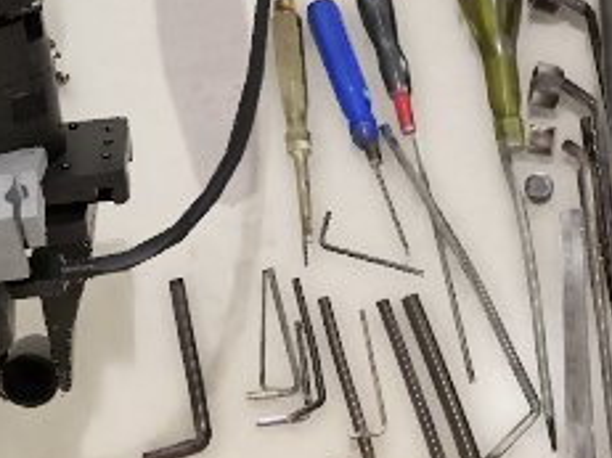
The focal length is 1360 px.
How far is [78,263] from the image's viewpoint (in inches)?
17.77

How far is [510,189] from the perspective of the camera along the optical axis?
637 millimetres

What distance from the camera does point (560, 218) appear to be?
63.3 cm

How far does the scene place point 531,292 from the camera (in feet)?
2.042

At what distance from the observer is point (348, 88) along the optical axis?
659mm

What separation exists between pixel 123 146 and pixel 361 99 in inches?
7.06

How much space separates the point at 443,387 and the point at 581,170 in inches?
4.73

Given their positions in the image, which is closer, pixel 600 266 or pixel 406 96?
pixel 600 266

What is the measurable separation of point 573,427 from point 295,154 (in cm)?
18.6

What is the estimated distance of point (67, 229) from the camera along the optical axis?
491 millimetres

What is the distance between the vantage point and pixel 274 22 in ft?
2.223

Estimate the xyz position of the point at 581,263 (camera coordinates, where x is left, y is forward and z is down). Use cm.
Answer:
(-12.7, 62.4, 1.6)

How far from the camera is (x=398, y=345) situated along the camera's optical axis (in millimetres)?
628

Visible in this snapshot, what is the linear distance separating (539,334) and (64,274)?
0.830 ft

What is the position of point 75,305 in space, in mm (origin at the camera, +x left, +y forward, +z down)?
(87, 512, 29)
